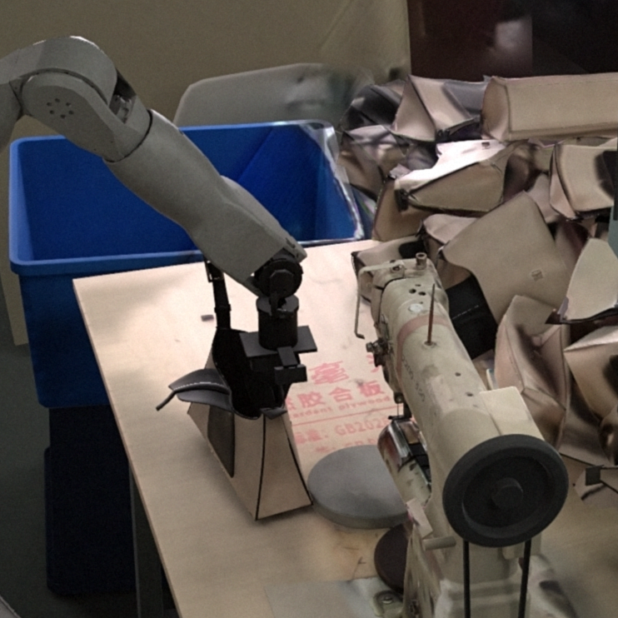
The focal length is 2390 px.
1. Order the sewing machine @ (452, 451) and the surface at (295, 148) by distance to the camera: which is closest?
The sewing machine @ (452, 451).
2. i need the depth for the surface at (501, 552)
2.98 m.
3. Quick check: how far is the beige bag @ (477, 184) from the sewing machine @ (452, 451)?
1.09 m.
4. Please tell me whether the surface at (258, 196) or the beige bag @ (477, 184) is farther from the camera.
The surface at (258, 196).
